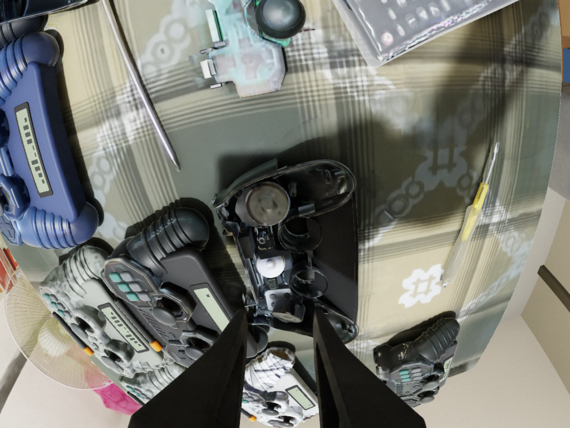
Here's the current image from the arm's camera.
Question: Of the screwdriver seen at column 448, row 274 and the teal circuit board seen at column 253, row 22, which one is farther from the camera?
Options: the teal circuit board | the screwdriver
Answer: the screwdriver

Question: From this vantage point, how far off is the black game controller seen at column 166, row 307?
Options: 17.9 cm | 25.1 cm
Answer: 17.9 cm

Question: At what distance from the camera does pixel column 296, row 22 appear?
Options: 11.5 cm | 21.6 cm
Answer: 11.5 cm

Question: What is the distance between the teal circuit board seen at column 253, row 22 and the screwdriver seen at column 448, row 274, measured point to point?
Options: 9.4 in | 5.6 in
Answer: 9.4 in

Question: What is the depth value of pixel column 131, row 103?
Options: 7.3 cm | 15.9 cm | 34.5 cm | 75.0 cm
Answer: 15.9 cm

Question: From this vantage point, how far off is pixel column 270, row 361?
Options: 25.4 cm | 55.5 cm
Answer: 25.4 cm

